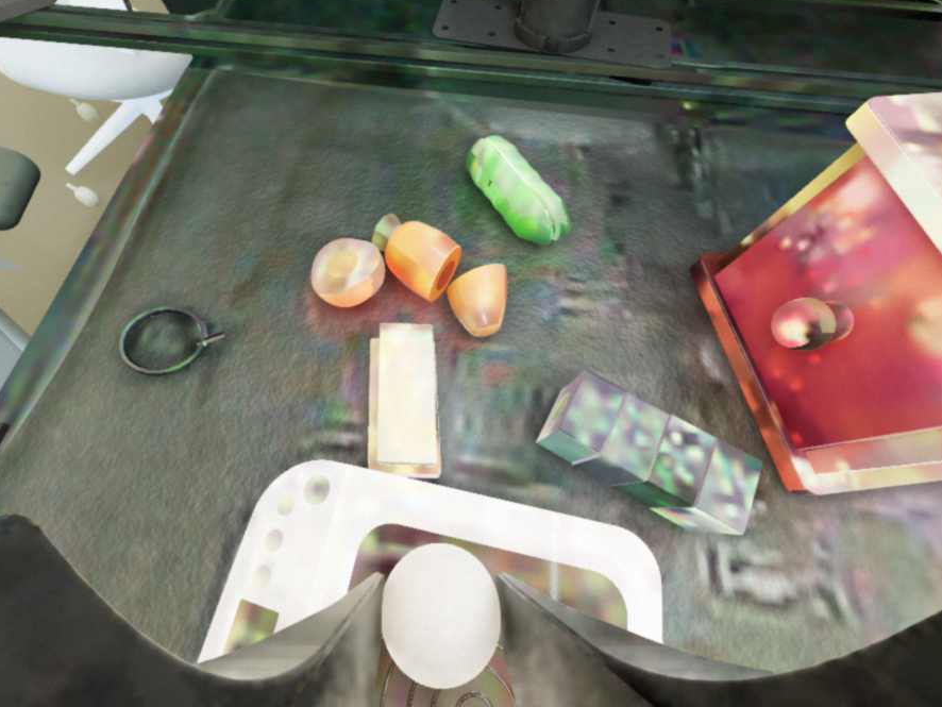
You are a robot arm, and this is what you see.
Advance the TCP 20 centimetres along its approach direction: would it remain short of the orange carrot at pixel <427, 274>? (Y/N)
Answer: N
